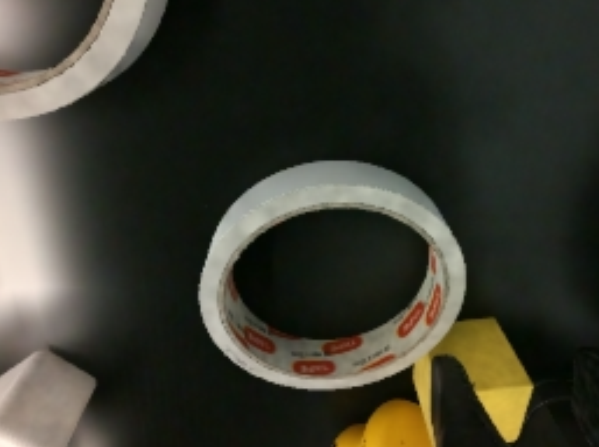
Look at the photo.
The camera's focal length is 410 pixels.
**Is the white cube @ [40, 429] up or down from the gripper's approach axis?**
Move the gripper down.

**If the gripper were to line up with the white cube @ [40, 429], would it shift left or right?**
It's left for the white cube @ [40, 429].

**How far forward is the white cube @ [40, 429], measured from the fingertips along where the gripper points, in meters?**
0.024 meters or so.

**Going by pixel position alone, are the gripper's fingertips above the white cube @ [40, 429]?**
Yes.

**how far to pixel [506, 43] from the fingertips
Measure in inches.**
3.9 inches.

